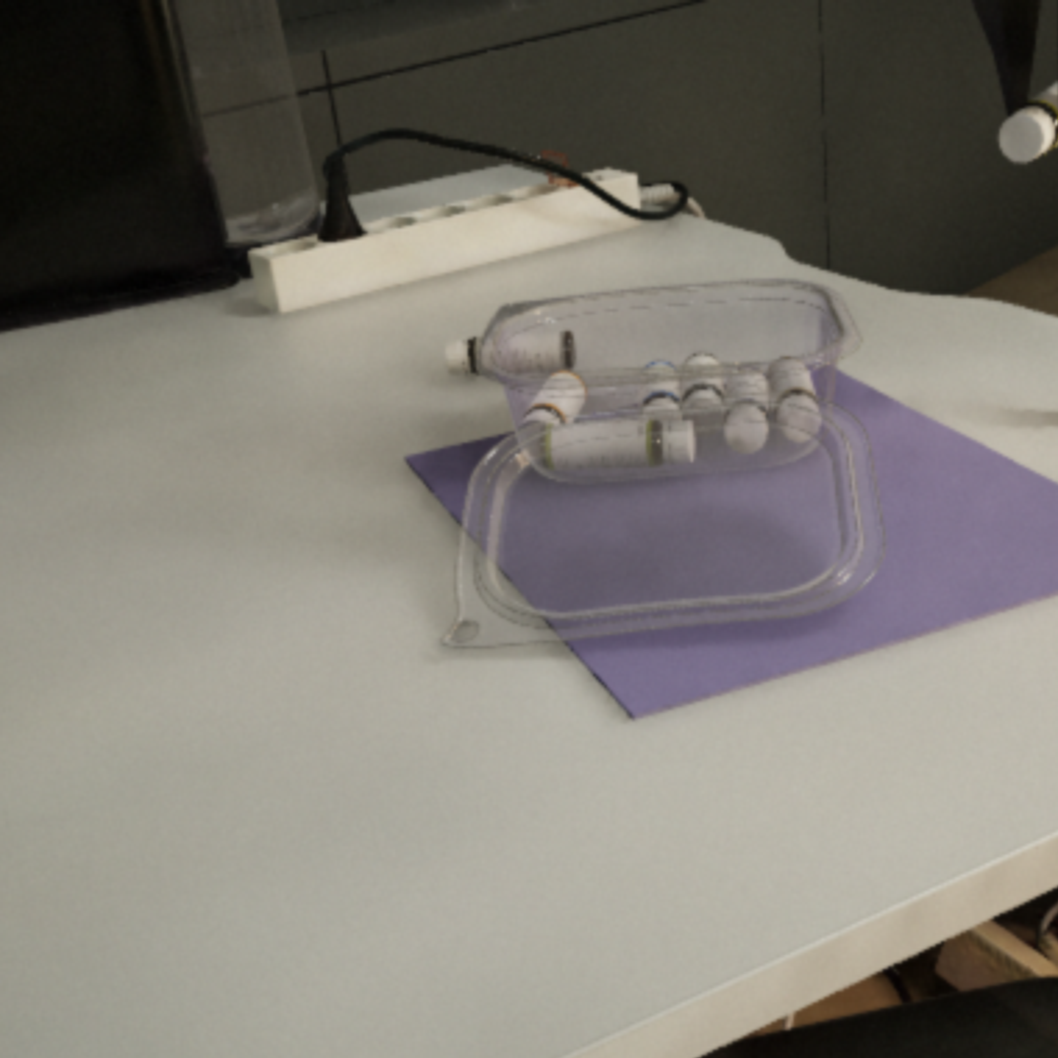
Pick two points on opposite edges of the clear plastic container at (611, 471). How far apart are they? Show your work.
Physical span ≈ 18.2 cm
Edges: (470, 479), (868, 435)
Span in the image = √((868 - 470)² + (479 - 435)²) = 400 px
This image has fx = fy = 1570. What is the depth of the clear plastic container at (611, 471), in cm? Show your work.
Distance from the camera = focal length × physical span / span in the image = 1570 × 18.2 / 400 = 71.4 cm
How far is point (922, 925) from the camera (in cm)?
48.8
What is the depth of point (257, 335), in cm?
111.5
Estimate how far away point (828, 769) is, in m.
0.549
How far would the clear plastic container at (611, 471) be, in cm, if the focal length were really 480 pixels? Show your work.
Distance from the camera = focal length × physical span / span in the image = 480 × 18.2 / 400 = 21.8 cm
